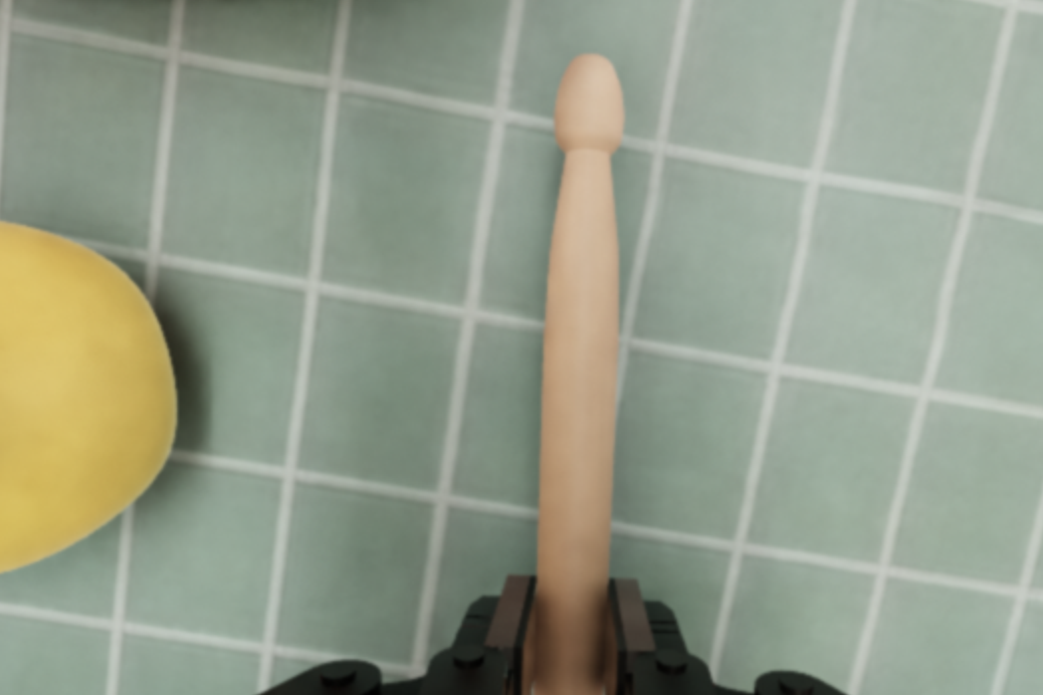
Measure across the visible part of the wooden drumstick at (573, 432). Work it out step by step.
True size ≈ 1.5 cm
Opposite edges: (541, 431), (614, 434)
Size in pixels = √((614 − 541)² + (434 − 431)²) = 73 px
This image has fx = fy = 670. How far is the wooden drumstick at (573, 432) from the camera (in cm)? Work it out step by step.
Depth = focal length × true size / size in pixels = 670 × 1.5 / 73 = 13.8 cm
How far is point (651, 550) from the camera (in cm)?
17.8
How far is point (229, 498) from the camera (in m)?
0.174
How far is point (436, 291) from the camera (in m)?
0.168
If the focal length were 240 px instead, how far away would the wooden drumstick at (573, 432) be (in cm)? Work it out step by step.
Depth = focal length × true size / size in pixels = 240 × 1.5 / 73 = 4.9 cm
